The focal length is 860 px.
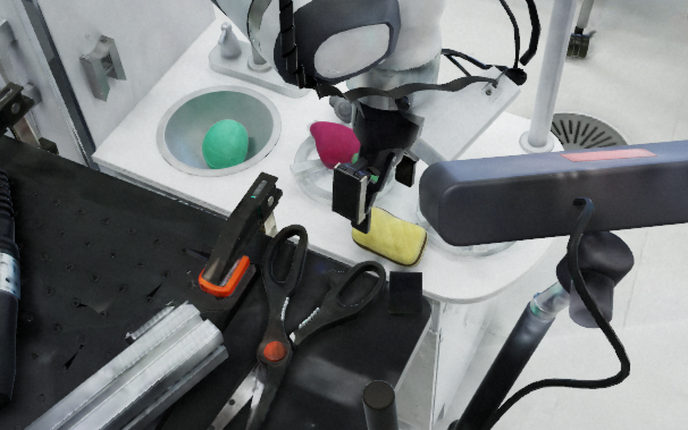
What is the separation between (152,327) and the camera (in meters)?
0.605

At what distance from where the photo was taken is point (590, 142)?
5.551 ft

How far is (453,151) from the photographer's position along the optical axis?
75.8 centimetres

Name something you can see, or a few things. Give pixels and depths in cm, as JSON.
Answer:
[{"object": "black scissors", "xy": [263, 386], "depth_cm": 62.2}, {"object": "faucet handle", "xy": [229, 43], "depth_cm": 118.6}]

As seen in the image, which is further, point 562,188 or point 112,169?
point 112,169

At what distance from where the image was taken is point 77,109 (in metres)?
1.078

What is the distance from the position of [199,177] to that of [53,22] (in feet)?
0.827

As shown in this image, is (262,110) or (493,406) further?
(262,110)

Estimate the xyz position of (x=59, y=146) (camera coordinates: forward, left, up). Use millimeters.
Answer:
(1123, 370, 89)

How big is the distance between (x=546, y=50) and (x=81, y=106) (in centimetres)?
56.6

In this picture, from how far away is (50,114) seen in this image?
106.7 cm

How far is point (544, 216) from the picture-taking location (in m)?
0.378

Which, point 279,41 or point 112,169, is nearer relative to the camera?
point 279,41

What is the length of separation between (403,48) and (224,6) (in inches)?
6.21

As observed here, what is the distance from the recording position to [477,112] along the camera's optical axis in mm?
789

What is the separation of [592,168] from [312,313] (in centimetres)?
31.9

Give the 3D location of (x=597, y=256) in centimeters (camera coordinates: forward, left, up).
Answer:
(40.3, -11.9, -2.0)

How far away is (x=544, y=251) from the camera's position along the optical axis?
3.284 feet
